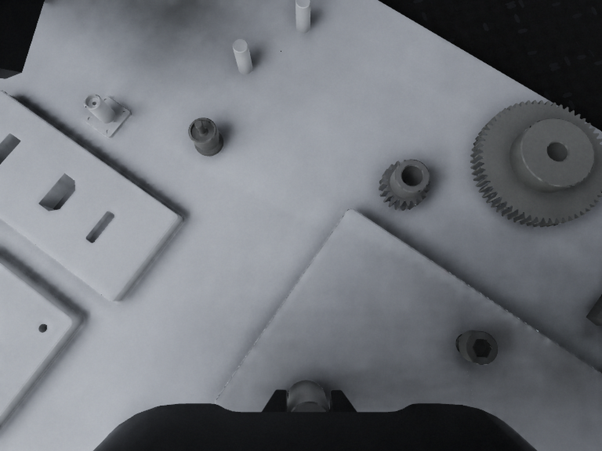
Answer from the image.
<question>In this picture, the large grey gear @ (554, 157) is left of the gripper or right?</question>
<answer>right</answer>
<question>Can you tell me how I should move the hand, sideways, vertically and forward or back, to get to the small bolt @ (474, 347) (m)? Round it.</question>
<answer>right by 0.07; up by 0.01; forward by 0.02</answer>
<question>Lining up with the small grey gear @ (411, 171) — what's the left/right and up/down move for the gripper (m)? Round it.</question>
<answer>right by 0.05; up by 0.07</answer>
